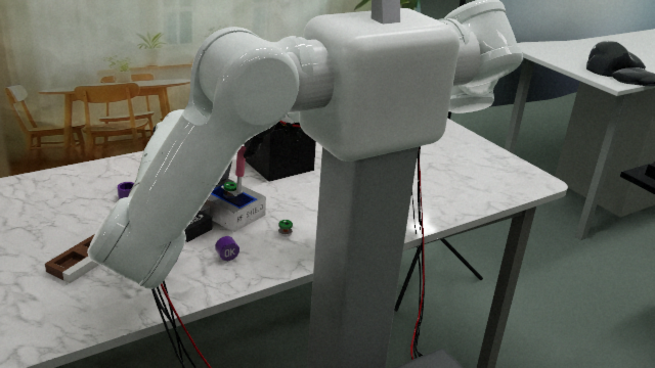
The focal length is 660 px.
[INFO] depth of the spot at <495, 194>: 1.74 m.
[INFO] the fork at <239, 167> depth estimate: 1.48 m.
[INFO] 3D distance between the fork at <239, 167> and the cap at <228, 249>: 0.20 m.
